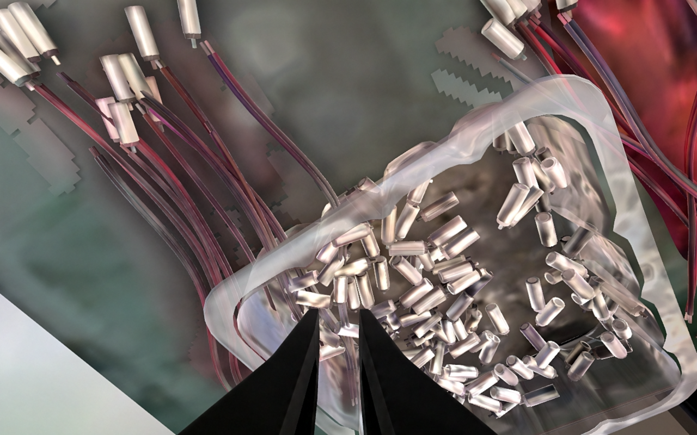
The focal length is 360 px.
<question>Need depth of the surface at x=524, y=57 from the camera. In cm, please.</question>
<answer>11.1 centimetres</answer>
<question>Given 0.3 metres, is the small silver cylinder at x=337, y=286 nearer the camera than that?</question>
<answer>yes</answer>
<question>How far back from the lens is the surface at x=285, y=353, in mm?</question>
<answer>79 millimetres</answer>
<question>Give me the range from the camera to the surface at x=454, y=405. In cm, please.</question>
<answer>6.0 centimetres</answer>
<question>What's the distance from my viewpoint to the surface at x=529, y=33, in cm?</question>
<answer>10.9 centimetres</answer>
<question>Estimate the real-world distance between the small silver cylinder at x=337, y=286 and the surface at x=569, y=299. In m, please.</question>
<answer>0.102 metres</answer>
